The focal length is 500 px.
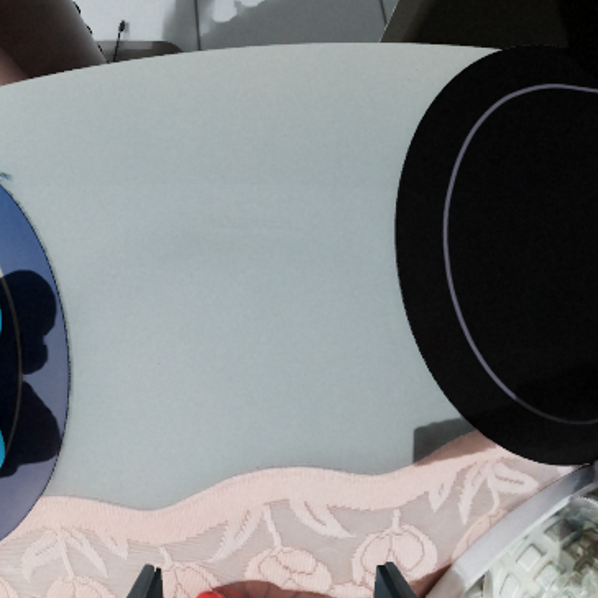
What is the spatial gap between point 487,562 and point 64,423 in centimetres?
27.3

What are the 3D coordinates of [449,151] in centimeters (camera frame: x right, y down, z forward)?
(9.4, -9.1, 29.5)

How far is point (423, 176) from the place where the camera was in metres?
0.293

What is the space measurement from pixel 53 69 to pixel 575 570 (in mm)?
714

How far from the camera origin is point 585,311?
307mm

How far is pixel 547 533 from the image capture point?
0.862ft

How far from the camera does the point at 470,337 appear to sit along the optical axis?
0.296 meters

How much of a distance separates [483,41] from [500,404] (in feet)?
1.241

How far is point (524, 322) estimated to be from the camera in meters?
0.301

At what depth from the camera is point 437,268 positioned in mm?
294

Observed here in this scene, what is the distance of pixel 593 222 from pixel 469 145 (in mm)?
108

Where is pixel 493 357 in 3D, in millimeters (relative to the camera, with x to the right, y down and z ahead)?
(122, 36, 298)

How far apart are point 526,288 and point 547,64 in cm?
16.3

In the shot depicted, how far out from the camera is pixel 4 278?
26.3 cm

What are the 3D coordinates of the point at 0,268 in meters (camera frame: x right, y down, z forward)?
(-0.177, -0.019, 0.262)

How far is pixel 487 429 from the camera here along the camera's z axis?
0.298 metres

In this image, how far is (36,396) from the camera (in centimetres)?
26.5
